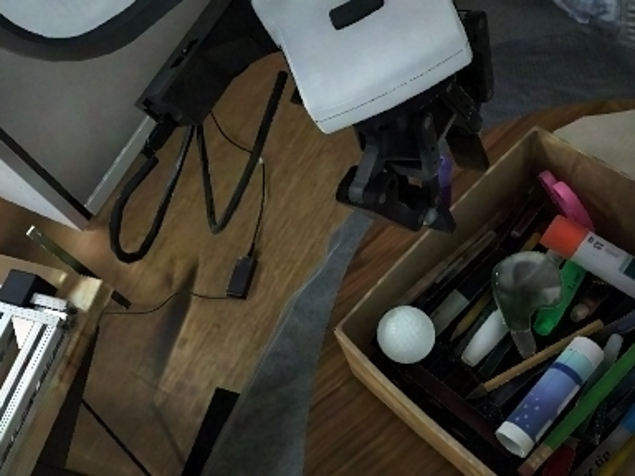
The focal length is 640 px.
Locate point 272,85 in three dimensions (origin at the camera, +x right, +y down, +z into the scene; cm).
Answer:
(-14.3, -47.9, 201.1)

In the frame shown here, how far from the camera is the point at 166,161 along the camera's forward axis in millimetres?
1966

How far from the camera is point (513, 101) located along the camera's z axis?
1161mm

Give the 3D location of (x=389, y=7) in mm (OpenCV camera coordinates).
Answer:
(26, -84, 235)

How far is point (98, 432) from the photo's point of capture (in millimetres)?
1588

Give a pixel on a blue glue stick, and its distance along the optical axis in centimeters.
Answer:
(516, 425), 43.1 centimeters

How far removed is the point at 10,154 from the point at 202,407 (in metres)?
0.803

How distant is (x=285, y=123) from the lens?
1923 millimetres

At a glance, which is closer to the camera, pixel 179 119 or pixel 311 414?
pixel 179 119

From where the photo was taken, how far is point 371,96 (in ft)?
0.773

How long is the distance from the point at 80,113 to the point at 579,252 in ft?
5.167

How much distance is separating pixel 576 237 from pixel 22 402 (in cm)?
65.4

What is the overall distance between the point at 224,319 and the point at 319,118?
145.8cm

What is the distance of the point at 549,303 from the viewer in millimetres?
475

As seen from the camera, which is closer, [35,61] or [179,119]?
[179,119]

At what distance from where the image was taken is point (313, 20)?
0.246 m

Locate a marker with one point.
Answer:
(619,437)

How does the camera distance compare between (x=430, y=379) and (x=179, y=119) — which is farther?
(x=430, y=379)

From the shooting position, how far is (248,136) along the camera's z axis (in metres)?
1.933
